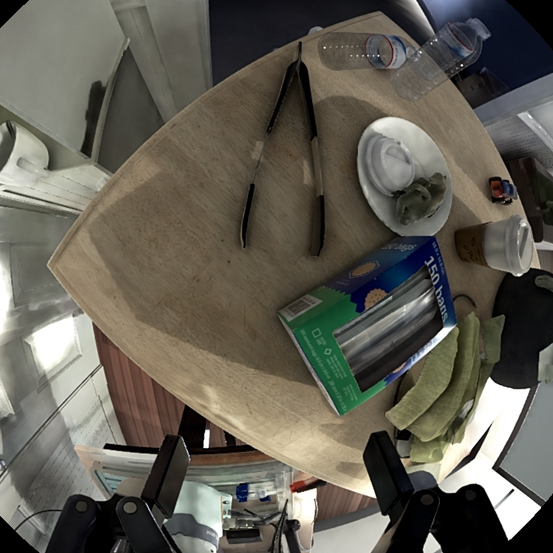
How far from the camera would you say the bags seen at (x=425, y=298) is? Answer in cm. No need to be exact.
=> Its depth is about 27 centimeters.
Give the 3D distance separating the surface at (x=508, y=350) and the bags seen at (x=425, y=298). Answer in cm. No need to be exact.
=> Best guess: 33 centimeters.
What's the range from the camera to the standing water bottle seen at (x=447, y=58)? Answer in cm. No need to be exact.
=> Around 18 centimeters.
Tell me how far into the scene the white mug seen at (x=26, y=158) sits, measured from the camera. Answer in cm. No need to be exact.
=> Approximately 20 centimeters.
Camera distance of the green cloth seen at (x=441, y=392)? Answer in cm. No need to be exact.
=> 31 centimeters or so.
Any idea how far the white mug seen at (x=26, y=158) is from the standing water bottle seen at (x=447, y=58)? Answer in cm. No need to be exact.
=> Just about 60 centimeters.
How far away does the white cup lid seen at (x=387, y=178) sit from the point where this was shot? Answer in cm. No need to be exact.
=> Somewhere near 27 centimeters.
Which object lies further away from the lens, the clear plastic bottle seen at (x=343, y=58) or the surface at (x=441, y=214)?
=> I think the surface at (x=441, y=214).
